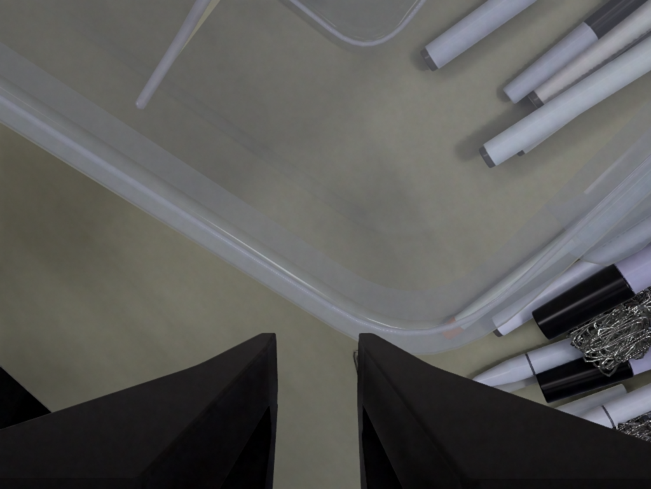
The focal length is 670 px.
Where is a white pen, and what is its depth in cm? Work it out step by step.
Pixel: (639, 398)
Edges: (625, 394), (635, 416)
Apparent size = √((635 − 625)² + (416 − 394)²) = 24 px
Real size ≈ 1.2 cm
Distance = focal length × real size / apparent size = 670 × 1.2 / 24 = 33.5 cm
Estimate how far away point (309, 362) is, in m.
0.356
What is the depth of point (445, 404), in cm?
6.4
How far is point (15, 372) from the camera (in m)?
0.358
